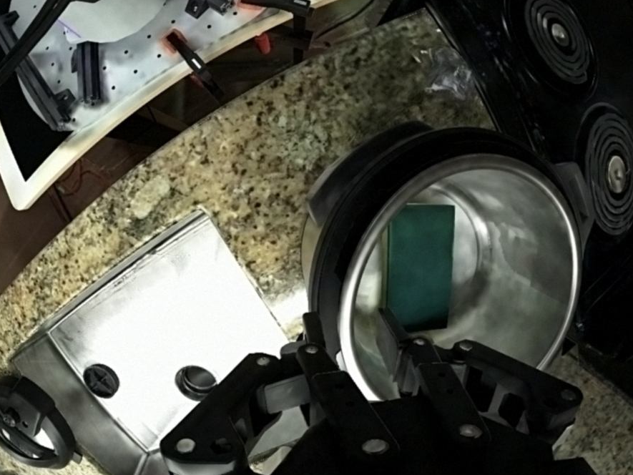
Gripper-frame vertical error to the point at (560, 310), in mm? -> Move the gripper 12 millimeters down.
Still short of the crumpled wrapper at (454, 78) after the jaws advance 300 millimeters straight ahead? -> nope
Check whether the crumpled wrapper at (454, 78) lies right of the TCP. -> yep
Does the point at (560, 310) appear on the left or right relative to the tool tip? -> Looks like right.
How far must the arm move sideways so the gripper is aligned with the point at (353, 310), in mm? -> About 8 millimeters to the right.
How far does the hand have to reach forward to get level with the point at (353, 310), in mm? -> 18 millimeters from the fingertips.
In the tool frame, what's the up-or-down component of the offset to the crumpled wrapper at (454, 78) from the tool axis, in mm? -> Approximately 214 millimeters up.
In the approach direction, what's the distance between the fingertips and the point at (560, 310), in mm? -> That'd be 23 millimeters.
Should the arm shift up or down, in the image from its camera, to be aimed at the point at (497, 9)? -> Head up to aim at the point at (497, 9).
